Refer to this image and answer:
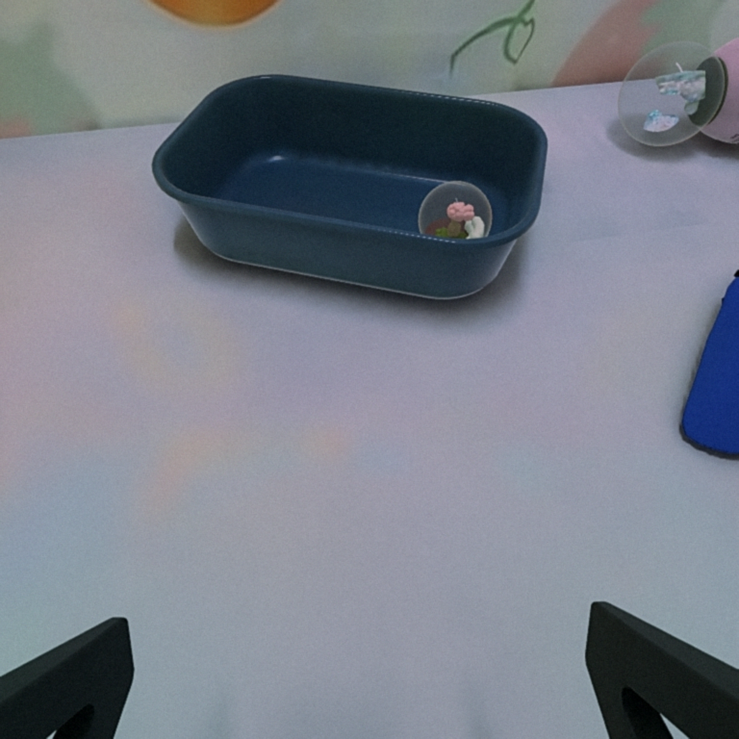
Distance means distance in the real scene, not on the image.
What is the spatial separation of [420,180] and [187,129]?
0.586ft

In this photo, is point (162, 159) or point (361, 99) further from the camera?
point (361, 99)

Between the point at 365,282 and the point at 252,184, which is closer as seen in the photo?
the point at 365,282

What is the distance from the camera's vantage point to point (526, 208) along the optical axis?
331 mm

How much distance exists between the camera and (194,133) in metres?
0.38

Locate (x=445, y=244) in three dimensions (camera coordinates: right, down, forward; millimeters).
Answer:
(42, -69, 296)

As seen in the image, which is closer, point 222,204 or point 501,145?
point 222,204

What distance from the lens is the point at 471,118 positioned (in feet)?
1.30

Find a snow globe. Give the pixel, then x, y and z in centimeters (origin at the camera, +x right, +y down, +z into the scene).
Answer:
(705, 90), at (25.6, -21.2, 40.7)

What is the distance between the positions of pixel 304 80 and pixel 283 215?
0.542 feet

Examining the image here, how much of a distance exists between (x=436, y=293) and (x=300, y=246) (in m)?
0.09

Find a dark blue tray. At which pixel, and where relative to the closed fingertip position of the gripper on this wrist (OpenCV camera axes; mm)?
(280, 184), offset (-69, -200, 323)

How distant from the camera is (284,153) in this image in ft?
1.47

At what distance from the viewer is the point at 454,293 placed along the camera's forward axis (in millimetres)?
342

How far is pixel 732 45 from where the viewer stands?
0.42 m

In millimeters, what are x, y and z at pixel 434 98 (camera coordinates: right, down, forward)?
(48, -199, 394)

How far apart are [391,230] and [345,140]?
172 millimetres

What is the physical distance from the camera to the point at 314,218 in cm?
30.6

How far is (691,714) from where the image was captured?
72 millimetres
